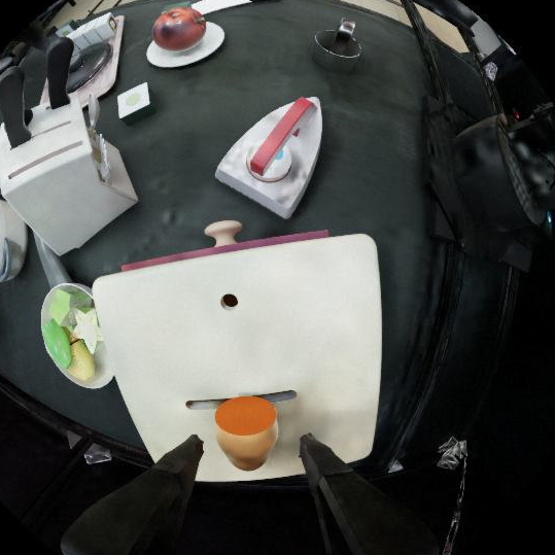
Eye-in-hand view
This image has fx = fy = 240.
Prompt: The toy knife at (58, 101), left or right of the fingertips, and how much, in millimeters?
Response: 131 millimeters left, roughly.

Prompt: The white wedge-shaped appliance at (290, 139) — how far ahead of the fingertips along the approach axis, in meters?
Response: Looks like 0.140 meters.

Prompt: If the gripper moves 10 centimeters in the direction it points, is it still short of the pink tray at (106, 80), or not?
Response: Yes

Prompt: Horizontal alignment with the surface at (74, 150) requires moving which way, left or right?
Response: left

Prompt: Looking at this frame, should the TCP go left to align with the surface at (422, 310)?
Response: No

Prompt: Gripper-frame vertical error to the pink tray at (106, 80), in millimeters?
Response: Shift 296 millimeters up.

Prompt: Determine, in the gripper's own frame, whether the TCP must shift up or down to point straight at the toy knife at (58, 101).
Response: You'd move up.

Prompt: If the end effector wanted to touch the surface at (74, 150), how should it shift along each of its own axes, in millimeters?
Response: It's 108 millimeters left, 147 millimeters up and 49 millimeters forward in the gripper's frame.

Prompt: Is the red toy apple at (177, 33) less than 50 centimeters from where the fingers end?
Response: Yes

